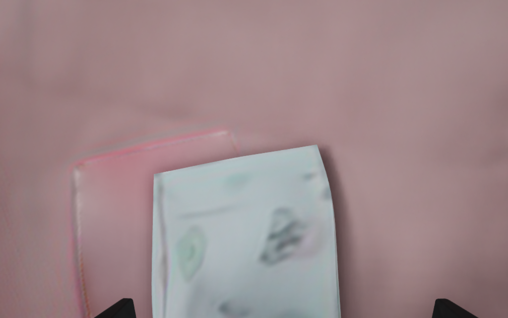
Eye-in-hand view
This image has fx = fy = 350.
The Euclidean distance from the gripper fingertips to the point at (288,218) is 0.036 metres.
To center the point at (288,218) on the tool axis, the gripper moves 0.004 metres right and 0.013 metres up.
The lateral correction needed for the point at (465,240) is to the right.
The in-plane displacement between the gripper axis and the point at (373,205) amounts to 0.041 metres right and 0.009 metres up.
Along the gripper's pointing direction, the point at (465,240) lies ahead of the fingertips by 0.047 metres.
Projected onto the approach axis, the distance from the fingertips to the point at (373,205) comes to 0.053 metres.
